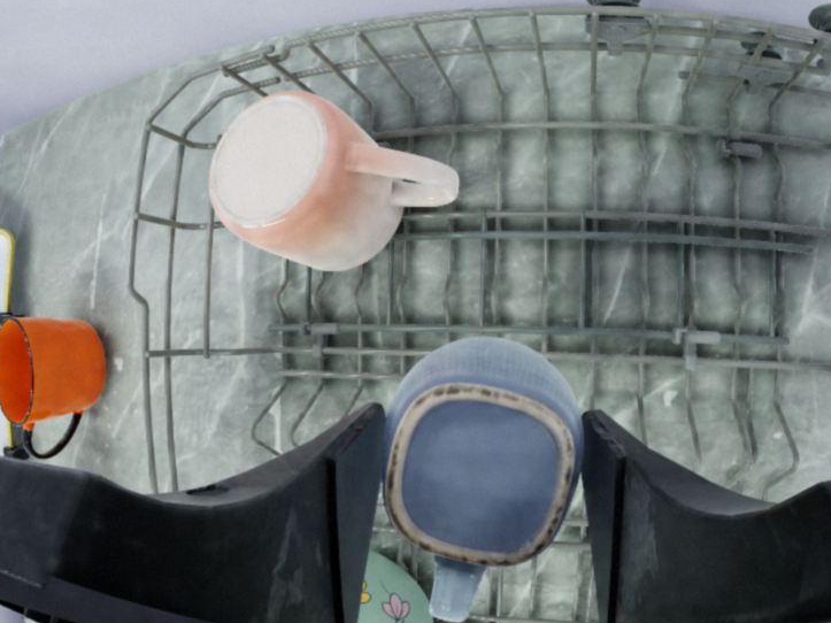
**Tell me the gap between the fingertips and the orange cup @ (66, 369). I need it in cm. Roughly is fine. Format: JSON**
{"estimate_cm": 39}

